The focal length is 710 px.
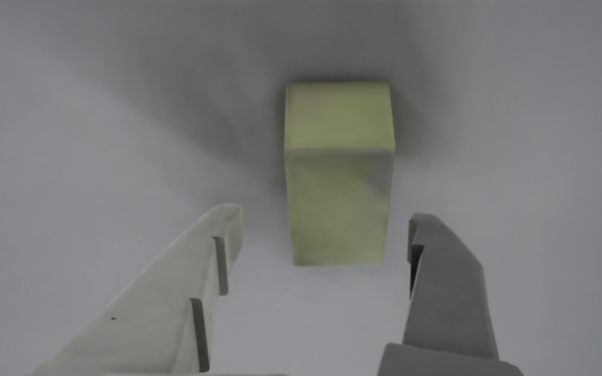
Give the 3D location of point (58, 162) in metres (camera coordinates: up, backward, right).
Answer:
(0.006, -0.164, -0.056)

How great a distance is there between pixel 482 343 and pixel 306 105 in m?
0.058

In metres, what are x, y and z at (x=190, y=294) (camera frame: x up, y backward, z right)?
(-0.017, -0.113, -0.018)

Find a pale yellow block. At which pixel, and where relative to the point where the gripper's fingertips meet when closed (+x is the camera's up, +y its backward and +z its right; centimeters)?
(339,195), offset (0.4, 0.9, 0.6)

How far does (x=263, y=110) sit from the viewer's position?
0.151m

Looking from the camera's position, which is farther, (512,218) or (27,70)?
(512,218)

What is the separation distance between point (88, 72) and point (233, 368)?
0.138m

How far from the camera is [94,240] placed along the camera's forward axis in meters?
0.189

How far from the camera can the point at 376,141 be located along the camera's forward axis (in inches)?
5.23

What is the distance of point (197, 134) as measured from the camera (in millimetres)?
157

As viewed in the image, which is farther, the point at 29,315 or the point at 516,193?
the point at 29,315

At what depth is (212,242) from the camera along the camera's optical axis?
0.129 metres

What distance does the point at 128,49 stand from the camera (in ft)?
0.454

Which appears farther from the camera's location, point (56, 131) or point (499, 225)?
point (499, 225)

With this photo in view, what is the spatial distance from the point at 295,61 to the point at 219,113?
22 mm

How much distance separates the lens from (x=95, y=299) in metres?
0.212

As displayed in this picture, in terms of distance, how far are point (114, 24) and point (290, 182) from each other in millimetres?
45

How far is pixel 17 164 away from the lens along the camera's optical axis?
0.165 metres
